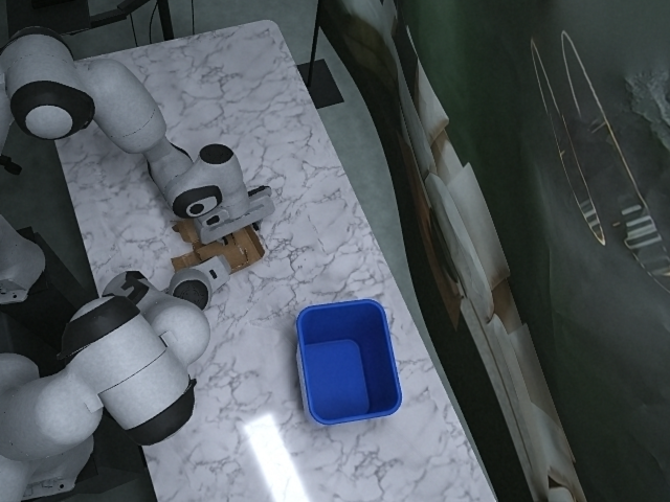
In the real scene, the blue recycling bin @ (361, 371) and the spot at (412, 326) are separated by 0.2 m, point to point.
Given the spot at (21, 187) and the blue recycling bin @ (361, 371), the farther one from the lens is the spot at (21, 187).
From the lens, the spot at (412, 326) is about 1.5 m away.
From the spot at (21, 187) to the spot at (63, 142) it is 0.9 m.
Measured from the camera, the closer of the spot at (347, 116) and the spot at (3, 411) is the spot at (3, 411).
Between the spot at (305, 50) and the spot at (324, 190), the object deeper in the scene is the spot at (305, 50).
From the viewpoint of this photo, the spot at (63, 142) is 1.6 m away.
